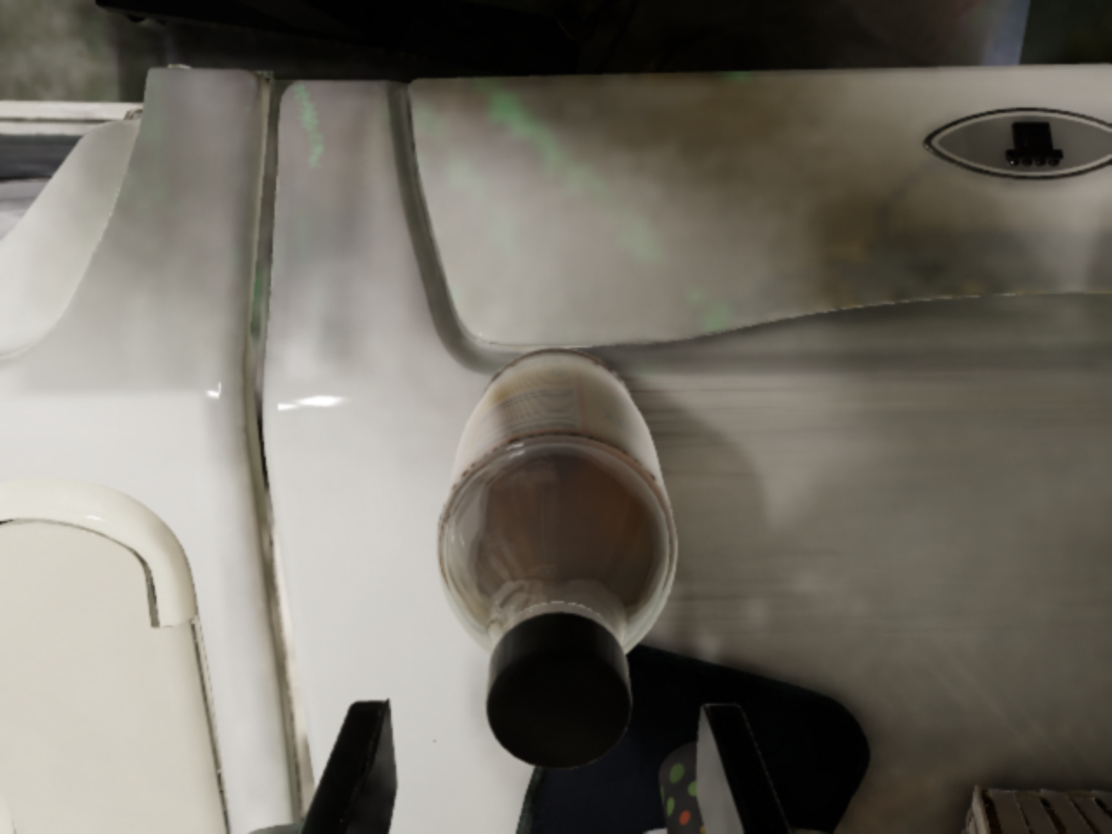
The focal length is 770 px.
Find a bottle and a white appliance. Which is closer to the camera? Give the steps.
Bottle: pixel (570, 461), depth ≈ 19.9 cm
White appliance: pixel (911, 158), depth ≈ 34.7 cm
Compare the depths: 19.9 < 34.7
Closer: bottle
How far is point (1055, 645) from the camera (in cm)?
37.3
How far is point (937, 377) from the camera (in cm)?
32.9
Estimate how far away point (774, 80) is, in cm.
35.6
